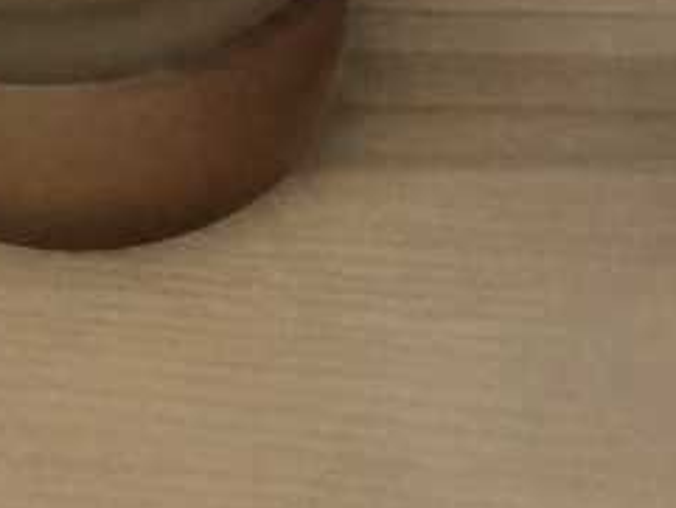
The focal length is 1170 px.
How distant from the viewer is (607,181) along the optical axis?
0.16m

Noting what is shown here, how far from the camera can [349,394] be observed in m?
0.14

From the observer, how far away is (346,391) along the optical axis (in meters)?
0.14

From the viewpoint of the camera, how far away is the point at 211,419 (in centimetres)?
13.4

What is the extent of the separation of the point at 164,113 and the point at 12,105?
1.6 centimetres

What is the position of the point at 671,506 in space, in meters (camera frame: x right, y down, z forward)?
(0.036, 0.027, 0.129)

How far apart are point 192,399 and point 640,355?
0.174 ft

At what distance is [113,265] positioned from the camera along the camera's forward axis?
5.75 inches

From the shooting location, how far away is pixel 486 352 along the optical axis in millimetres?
140

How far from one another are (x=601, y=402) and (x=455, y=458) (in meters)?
0.02

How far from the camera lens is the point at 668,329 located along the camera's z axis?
142mm

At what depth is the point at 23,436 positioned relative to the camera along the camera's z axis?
133 millimetres

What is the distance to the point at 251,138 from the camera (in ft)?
0.46

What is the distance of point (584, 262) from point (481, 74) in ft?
0.11

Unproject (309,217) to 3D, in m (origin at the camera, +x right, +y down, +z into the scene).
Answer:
(-0.004, -0.005, 0.151)

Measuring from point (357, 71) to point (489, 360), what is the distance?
49mm

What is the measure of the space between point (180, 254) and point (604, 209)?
0.06 metres

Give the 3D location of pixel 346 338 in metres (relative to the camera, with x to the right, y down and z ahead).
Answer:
(0.001, 0.010, 0.141)
